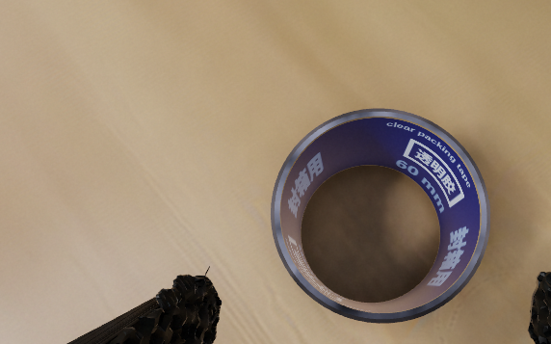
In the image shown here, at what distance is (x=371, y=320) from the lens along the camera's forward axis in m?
0.09

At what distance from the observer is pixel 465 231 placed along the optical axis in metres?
0.11

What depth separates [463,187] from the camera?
0.366 feet

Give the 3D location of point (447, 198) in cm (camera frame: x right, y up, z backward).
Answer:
(8.5, -1.4, -13.0)

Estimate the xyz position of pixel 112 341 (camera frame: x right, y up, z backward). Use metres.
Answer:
(-0.026, -0.031, -0.057)

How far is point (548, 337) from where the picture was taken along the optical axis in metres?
0.06

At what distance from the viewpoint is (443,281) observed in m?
0.10

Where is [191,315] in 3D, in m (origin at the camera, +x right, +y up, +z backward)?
(-0.018, -0.037, -0.077)

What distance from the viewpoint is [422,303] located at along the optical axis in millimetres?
95

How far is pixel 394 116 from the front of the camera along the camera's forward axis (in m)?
0.12

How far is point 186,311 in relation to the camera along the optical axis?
7.6 centimetres

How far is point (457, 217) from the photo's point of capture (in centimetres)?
12.1
